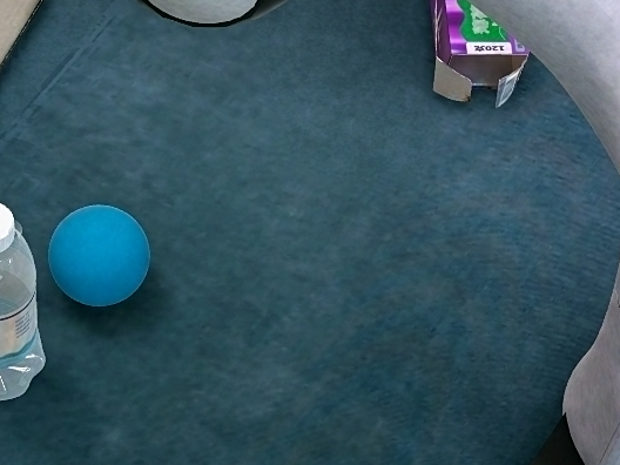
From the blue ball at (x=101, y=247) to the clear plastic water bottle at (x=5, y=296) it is 11 cm.
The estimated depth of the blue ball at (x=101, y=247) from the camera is 218 cm.
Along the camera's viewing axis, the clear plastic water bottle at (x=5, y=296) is 209 cm out.
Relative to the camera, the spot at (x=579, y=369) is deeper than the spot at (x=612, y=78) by 35 cm.
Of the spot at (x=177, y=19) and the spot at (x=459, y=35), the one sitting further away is the spot at (x=459, y=35).
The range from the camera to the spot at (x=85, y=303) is 220 cm.
